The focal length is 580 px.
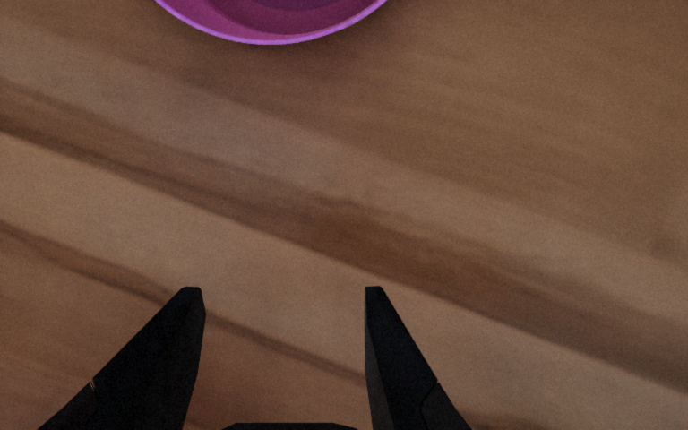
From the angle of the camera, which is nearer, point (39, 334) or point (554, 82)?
point (554, 82)

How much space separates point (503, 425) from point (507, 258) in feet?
0.23

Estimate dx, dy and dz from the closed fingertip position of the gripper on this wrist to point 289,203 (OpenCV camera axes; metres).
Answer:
(-0.006, -0.027, 0.097)

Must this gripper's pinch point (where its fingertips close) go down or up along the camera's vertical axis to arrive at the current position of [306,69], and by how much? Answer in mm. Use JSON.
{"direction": "up", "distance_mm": 80}

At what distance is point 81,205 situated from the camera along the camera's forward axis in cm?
25.0

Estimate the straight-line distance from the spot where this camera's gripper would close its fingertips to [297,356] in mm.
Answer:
113

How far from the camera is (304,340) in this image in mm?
246

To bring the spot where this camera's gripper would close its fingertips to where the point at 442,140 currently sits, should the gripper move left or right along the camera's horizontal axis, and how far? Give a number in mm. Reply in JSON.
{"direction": "right", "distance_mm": 55}

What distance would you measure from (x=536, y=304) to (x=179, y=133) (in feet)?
0.53

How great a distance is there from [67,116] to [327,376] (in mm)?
156

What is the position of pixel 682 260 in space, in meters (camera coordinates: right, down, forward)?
(0.130, 0.017, 0.222)

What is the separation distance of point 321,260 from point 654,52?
0.15 meters

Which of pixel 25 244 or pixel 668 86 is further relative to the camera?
pixel 25 244

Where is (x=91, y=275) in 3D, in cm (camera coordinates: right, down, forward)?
(-11.1, 2.7, 25.5)

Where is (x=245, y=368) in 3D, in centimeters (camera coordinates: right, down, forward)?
(-4.3, 6.7, 25.2)

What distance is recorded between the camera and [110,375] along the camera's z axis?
111 millimetres

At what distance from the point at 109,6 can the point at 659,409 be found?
0.28m

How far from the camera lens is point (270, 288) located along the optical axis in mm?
245

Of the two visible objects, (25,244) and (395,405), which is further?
(25,244)

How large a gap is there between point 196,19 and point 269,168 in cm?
6.8

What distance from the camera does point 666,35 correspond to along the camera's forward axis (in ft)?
0.69

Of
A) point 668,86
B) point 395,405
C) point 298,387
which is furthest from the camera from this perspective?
point 298,387

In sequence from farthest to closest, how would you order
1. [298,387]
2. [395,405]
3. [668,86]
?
[298,387] > [668,86] > [395,405]

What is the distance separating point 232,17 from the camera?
222 mm

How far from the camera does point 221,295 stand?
248 millimetres

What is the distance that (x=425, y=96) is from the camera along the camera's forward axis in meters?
0.23

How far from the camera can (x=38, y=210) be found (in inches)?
9.97
